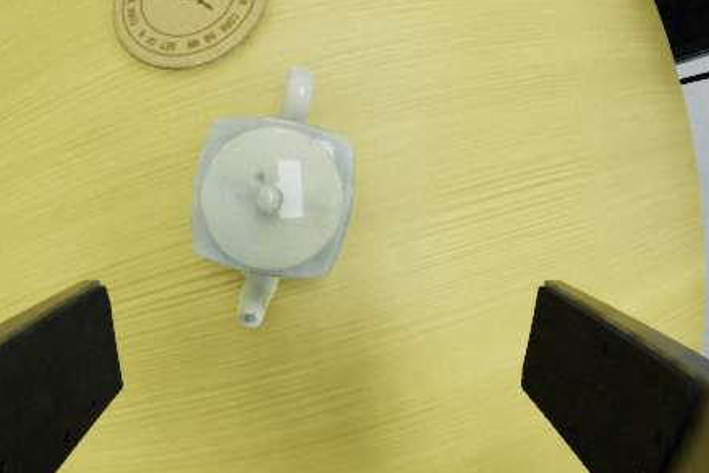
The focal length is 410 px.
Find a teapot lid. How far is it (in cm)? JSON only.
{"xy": [250, 191], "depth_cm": 15.0}
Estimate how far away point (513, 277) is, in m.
0.237
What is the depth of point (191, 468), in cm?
24.6
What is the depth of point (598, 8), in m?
0.214
